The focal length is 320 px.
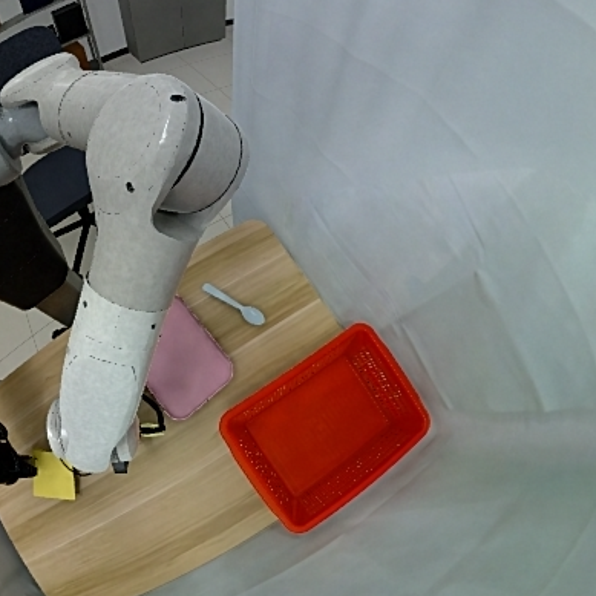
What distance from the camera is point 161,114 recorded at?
162 millimetres

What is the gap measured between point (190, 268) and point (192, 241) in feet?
1.60

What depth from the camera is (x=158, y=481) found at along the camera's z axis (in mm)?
515

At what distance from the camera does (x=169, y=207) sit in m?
0.23

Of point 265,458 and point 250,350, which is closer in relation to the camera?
point 265,458

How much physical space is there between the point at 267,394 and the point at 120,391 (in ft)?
1.05

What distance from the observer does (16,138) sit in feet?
0.83

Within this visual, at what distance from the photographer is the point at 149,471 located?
520 mm

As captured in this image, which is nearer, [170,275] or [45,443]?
[170,275]

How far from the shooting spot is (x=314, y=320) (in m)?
0.69

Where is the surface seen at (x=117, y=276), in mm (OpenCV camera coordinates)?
(-131, -18, 205)

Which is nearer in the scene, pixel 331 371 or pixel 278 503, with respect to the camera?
pixel 278 503

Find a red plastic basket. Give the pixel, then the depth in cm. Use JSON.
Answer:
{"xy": [339, 414], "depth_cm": 62.3}

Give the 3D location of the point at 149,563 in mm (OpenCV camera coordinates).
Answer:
(-303, 544, 439)

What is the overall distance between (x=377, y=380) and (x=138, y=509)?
0.57 meters

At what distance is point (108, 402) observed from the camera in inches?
8.97

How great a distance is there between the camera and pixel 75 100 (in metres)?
0.20

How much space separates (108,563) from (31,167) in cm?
161.4
